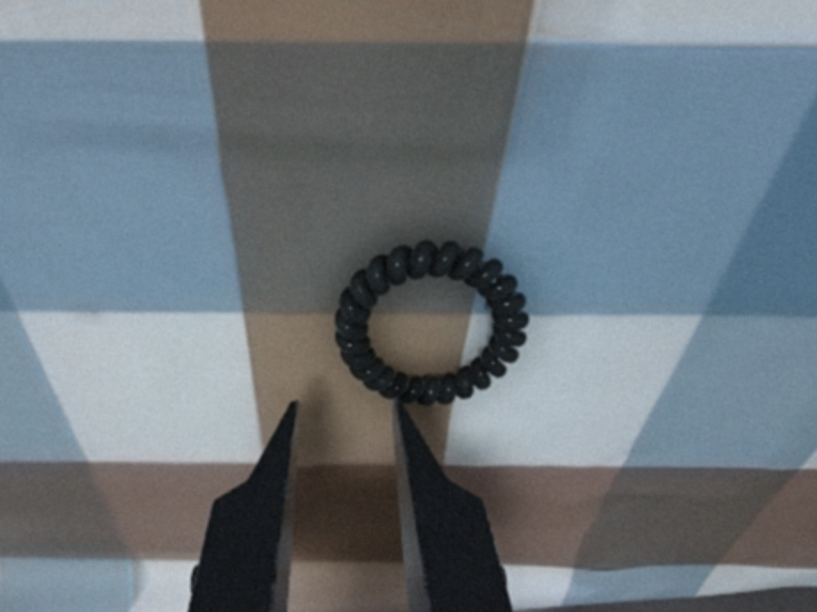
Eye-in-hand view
Q1. Along the viewing direction, how far away is the black coil hair tie?
A1. 12.2 cm

Q2. would the black coil hair tie be more than 2 cm across
Write 1 for yes and 0 for no.
A2. 1

